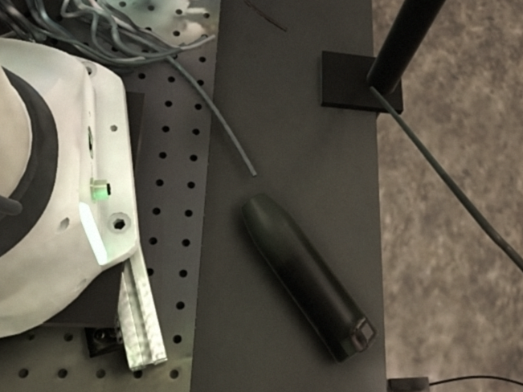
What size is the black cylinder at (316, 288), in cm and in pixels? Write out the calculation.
Real size ≈ 15.0 cm
Opposite edges: (253, 196), (361, 352)
Apparent size = sqrt((361 - 253)^2 + (352 - 196)^2) = 190 px
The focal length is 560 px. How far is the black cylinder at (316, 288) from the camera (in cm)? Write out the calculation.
Distance from the camera = focal length * real size / apparent size = 560 * 15.0 / 190 = 44.2 cm
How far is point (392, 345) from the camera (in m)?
1.290
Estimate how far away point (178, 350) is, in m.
0.423
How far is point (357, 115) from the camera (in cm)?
55.3
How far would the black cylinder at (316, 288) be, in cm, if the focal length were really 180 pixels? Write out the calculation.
Distance from the camera = focal length * real size / apparent size = 180 * 15.0 / 190 = 14.2 cm
